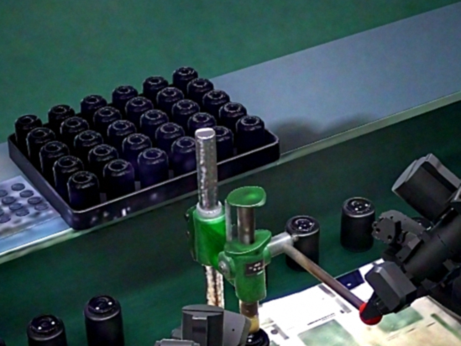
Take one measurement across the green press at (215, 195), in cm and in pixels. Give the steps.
True size ~ 26.2 cm
Endpoints: (196, 130), (248, 303)
Apparent size = sqrt((248 - 196)**2 + (303 - 130)**2) = 181 px
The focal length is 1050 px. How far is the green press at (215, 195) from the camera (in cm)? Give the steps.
Distance from the camera = focal length * true size / apparent size = 1050 * 26.2 / 181 = 152.0 cm
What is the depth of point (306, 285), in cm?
190.3
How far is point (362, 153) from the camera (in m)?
2.27
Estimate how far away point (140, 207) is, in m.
2.08
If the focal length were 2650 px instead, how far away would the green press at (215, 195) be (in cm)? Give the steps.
Distance from the camera = focal length * true size / apparent size = 2650 * 26.2 / 181 = 383.6 cm
